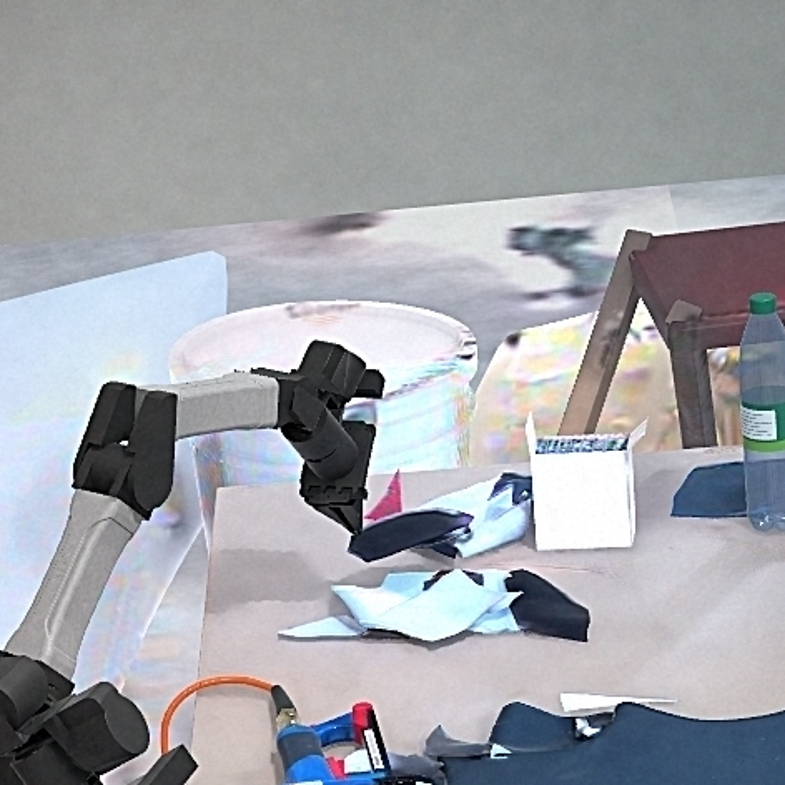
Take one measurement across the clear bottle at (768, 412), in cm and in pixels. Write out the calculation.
Real span: about 25.7 cm
Endpoints: (763, 314), (775, 528)
Apparent span = sqrt((775 - 763)^2 + (528 - 314)^2) = 214 px
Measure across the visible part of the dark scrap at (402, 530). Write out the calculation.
Real span: about 14.3 cm
Endpoints: (347, 549), (460, 512)
Apparent span = sqrt((460 - 347)^2 + (549 - 512)^2) = 119 px
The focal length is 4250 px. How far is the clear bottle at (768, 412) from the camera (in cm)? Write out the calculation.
Distance = focal length * real span / apparent span = 4250 * 25.7 / 214 = 510.4 cm
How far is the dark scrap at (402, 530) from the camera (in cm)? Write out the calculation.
Distance = focal length * real span / apparent span = 4250 * 14.3 / 119 = 510.7 cm
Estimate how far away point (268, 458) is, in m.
6.110
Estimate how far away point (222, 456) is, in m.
6.157
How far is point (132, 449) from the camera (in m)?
4.501
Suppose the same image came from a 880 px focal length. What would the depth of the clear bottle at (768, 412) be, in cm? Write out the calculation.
Distance = focal length * real span / apparent span = 880 * 25.7 / 214 = 105.7 cm
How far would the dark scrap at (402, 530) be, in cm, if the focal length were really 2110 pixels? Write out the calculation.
Distance = focal length * real span / apparent span = 2110 * 14.3 / 119 = 253.6 cm
